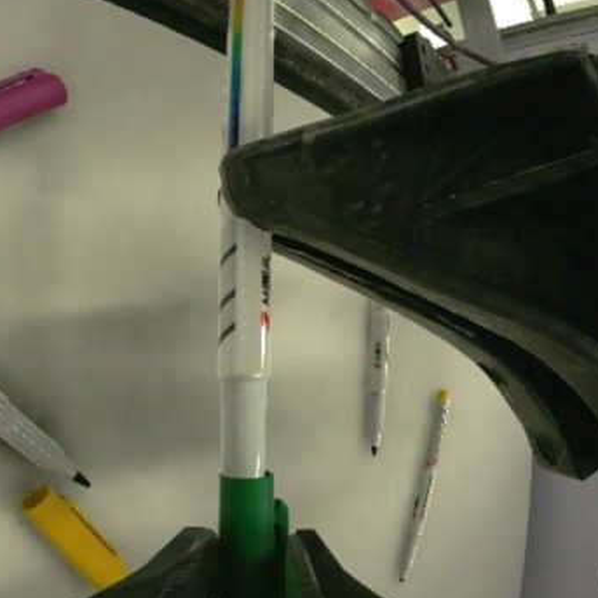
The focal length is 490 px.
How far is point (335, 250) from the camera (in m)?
0.09
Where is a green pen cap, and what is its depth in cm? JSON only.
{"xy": [257, 591], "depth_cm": 8.9}
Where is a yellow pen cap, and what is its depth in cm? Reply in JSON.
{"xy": [58, 516], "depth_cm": 12.1}
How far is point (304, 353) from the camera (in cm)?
22.2
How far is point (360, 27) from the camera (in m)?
0.28
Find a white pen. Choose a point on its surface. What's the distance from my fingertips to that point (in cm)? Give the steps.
Where the fingertips would meet: at (253, 587), depth: about 9.9 cm
White pen: at (243, 384), depth: about 9.1 cm
Ahead = object depth - fingertip depth = 9.1 - 9.9 = -0.8 cm
Right of the fingertips: about -0.1 cm
Down from the fingertips: about -4.5 cm
Distance = sqrt(ahead^2 + right^2 + down^2) = sqrt((-0.8)^2 + (-0.1)^2 + (-4.5)^2) = 4.6 cm
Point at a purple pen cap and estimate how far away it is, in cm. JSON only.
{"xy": [0, 117], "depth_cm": 11.1}
